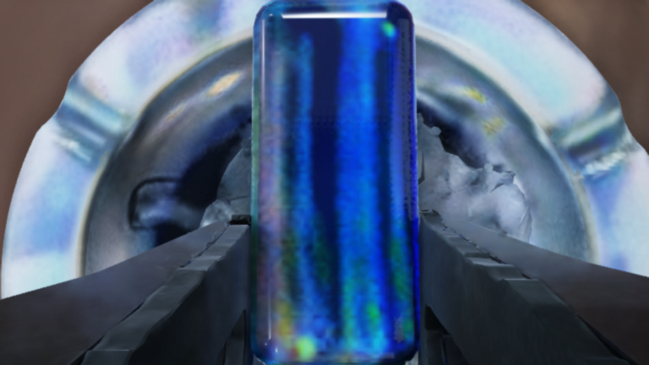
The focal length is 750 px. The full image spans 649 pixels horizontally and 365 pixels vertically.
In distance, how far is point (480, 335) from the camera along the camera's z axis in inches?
2.42

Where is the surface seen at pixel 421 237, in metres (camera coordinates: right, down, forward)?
(0.012, 0.007, 0.095)

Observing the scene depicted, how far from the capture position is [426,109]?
15.1cm

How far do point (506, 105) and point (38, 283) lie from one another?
0.299 ft

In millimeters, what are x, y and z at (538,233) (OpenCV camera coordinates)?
(42, 10, 145)

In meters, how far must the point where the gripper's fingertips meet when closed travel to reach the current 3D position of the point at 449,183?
0.050

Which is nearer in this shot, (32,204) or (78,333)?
(78,333)

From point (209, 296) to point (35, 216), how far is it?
80mm

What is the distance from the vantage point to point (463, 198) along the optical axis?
14.4 cm

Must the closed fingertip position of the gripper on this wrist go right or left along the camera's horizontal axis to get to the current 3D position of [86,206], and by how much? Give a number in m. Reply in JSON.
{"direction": "left", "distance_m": 0.044}

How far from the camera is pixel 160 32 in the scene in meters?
0.137

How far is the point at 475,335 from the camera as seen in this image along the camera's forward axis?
0.063 meters

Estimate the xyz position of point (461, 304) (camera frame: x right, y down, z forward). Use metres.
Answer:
(0.013, 0.011, 0.069)

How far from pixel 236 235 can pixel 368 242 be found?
0.018 m

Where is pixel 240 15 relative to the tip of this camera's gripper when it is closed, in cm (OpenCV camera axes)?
(-1.7, -4.1, 3.6)

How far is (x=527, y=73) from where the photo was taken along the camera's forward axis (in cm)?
13.6

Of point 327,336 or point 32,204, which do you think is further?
point 32,204

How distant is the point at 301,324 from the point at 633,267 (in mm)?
68

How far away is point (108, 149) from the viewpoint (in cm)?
13.7

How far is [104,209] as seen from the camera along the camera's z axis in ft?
0.453

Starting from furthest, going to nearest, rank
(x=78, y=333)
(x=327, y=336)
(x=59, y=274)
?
(x=59, y=274) > (x=327, y=336) > (x=78, y=333)

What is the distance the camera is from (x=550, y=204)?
0.142 metres

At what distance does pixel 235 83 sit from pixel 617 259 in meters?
0.079

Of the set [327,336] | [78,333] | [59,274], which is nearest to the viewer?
[78,333]

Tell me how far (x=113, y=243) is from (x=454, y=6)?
0.078m

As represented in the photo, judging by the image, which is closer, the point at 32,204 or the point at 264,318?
the point at 264,318

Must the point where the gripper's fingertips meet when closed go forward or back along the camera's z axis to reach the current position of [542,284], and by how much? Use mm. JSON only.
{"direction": "back", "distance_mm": 49}
